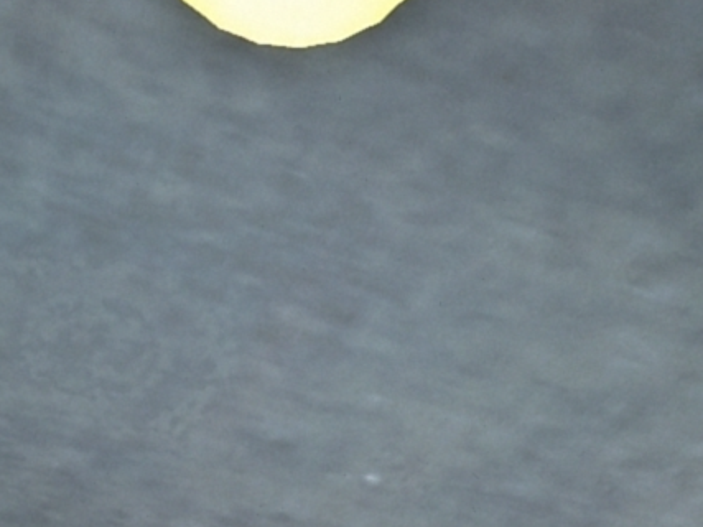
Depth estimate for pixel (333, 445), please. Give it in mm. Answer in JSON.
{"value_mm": 273}
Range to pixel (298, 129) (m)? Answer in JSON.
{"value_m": 0.207}
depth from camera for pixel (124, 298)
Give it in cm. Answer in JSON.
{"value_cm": 23.7}
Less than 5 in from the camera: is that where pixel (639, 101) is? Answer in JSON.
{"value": false}
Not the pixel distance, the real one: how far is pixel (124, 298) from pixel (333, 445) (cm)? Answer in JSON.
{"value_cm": 6.9}
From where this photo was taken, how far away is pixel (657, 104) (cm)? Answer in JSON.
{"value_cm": 20.6}
